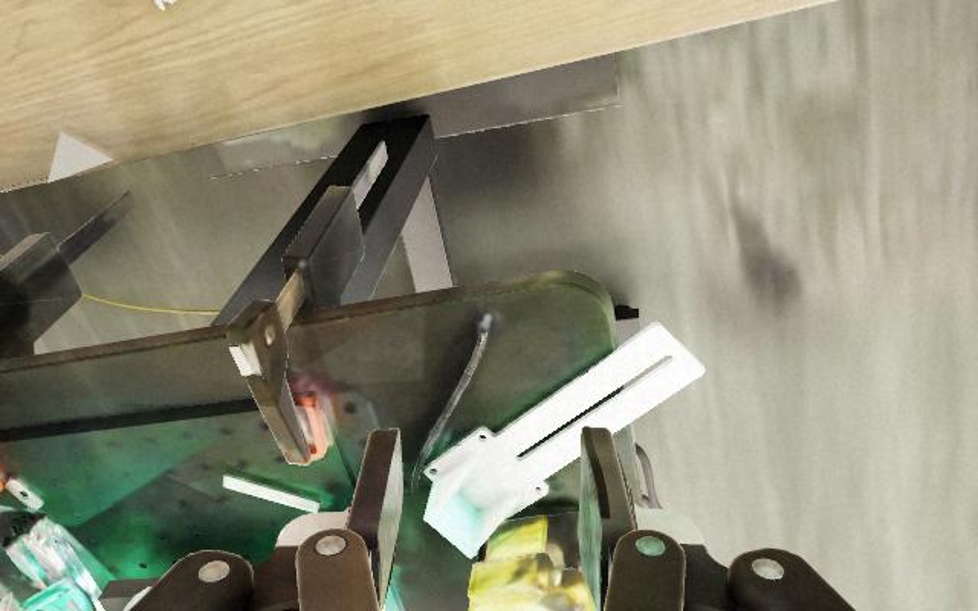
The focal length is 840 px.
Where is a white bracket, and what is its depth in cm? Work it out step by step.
Position in the image: (472, 494)
Edge pixels: (432, 525), (671, 334)
Apparent size = sqrt((671 - 432)^2 + (525 - 334)^2) = 306 px
Actual size ≈ 17.4 cm
Depth = focal length * actual size / apparent size = 840 * 17.4 / 306 = 47.8 cm
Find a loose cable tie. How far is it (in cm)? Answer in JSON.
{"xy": [414, 475], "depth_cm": 50.9}
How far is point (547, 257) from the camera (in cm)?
132.8
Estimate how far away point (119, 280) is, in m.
1.443
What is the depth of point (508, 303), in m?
0.446
